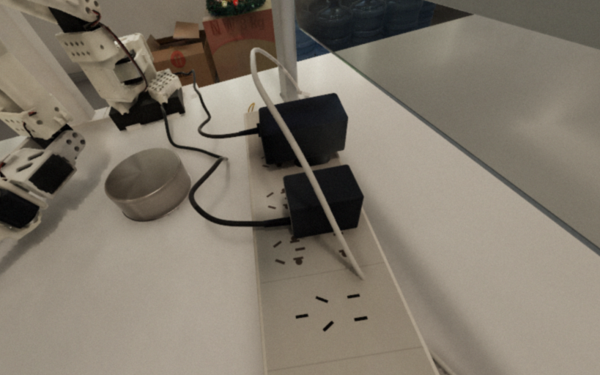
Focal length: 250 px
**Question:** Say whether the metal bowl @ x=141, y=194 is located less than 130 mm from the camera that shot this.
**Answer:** No.

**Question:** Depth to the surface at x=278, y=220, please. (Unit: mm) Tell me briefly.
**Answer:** 166 mm or so.

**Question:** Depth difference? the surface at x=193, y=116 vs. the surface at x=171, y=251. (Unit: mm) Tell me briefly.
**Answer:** Close to 151 mm.

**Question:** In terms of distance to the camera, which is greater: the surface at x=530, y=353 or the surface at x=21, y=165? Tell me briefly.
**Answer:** That would be the surface at x=21, y=165.

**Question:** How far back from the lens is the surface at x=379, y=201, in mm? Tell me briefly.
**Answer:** The camera is 238 mm from the surface at x=379, y=201.

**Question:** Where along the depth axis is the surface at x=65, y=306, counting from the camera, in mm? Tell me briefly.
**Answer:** Somewhere near 176 mm.

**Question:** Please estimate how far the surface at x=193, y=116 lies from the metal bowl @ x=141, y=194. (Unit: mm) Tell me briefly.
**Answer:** Looks like 187 mm.

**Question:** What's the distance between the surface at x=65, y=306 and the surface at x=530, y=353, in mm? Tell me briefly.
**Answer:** Around 325 mm.

